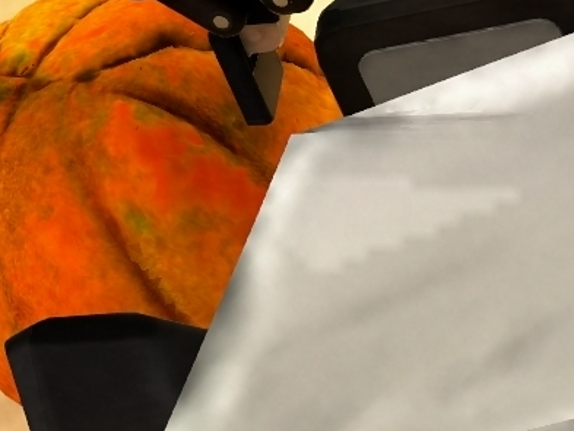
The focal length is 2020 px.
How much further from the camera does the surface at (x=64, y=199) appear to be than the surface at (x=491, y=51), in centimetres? Approximately 11.9 cm
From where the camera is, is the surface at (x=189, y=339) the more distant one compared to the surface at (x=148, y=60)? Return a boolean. False
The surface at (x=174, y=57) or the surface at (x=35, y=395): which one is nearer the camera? The surface at (x=35, y=395)
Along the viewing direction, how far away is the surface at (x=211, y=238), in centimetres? Approximately 54.4 cm
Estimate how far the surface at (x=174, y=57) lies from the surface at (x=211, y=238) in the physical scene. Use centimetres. Approximately 5.5 cm
